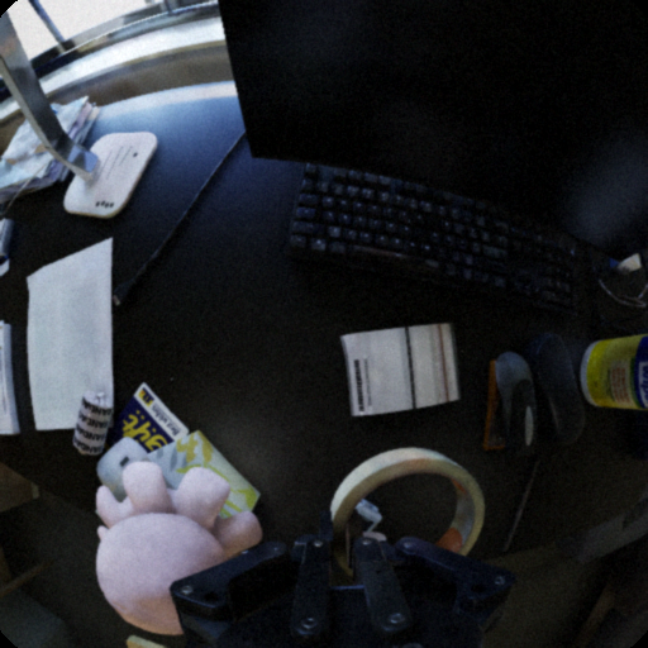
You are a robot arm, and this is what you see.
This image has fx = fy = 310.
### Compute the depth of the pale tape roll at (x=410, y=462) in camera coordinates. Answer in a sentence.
I'd say 14.9 cm.

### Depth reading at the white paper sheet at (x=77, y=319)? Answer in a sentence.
The camera is 37.0 cm from the white paper sheet at (x=77, y=319).

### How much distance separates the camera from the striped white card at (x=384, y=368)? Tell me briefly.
Somewhere near 36.0 cm.

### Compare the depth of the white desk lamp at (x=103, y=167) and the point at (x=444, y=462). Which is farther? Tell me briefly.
Probably the white desk lamp at (x=103, y=167).

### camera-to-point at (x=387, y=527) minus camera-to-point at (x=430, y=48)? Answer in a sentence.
The point at (x=387, y=527) sits 19.1 cm further back.

